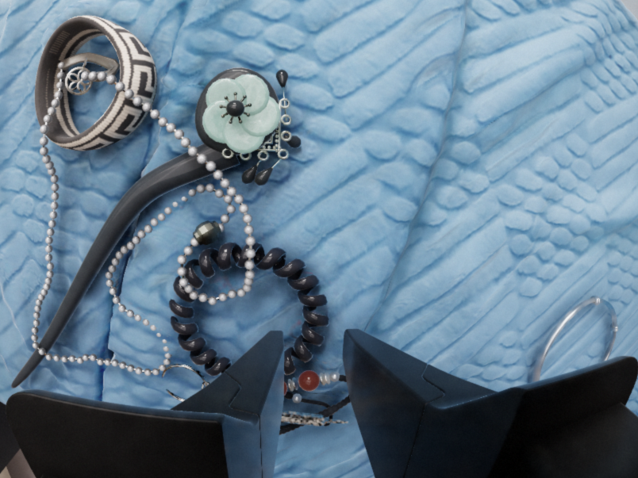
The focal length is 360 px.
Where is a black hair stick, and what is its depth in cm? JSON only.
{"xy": [232, 117], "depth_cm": 9.8}
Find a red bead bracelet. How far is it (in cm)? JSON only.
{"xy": [311, 380], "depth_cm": 12.0}
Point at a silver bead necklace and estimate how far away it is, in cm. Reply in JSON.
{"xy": [211, 230], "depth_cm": 11.3}
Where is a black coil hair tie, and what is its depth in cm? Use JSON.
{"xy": [266, 264], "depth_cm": 11.3}
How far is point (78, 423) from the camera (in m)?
0.030
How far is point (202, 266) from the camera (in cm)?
11.2
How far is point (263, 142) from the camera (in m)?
0.105
